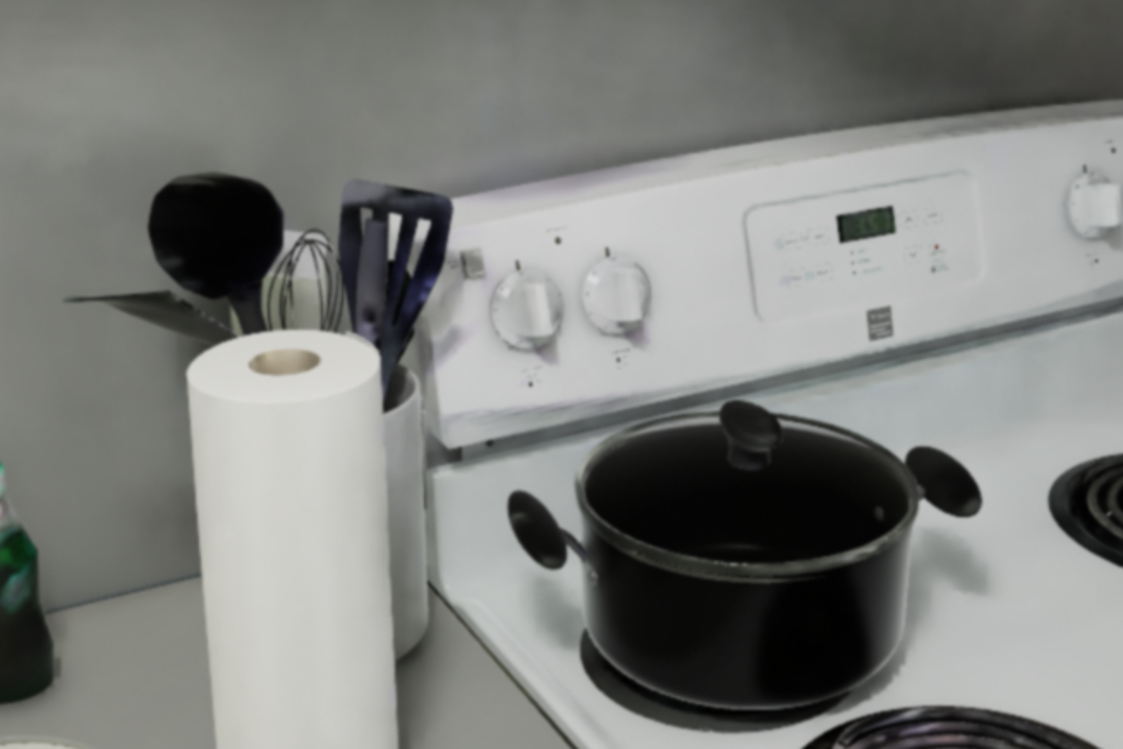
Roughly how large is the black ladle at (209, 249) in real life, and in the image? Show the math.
True span ≈ 8.3 cm
Endpoints: (149, 238), (274, 262)
Span in pixels = √((274 − 149)² + (262 − 238)²) = 127 px
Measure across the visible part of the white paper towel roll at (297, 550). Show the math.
True span ≈ 10.0 cm
Endpoints: (201, 556), (389, 546)
Span in pixels = √((389 − 201)² + (556 − 546)²) = 188 px
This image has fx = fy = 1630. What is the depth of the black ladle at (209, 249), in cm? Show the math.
Depth = focal length × true span / span in pixels = 1630 × 8.3 / 127 = 106.5 cm
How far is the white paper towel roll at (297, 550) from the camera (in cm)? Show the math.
Depth = focal length × true span / span in pixels = 1630 × 10.0 / 188 = 86.7 cm
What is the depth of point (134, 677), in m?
1.09
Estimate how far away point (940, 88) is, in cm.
142.8
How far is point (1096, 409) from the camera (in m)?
1.49
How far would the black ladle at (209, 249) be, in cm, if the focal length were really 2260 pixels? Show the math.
Depth = focal length × true span / span in pixels = 2260 × 8.3 / 127 = 147.7 cm
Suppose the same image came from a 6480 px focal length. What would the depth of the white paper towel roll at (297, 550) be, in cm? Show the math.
Depth = focal length × true span / span in pixels = 6480 × 10.0 / 188 = 344.7 cm
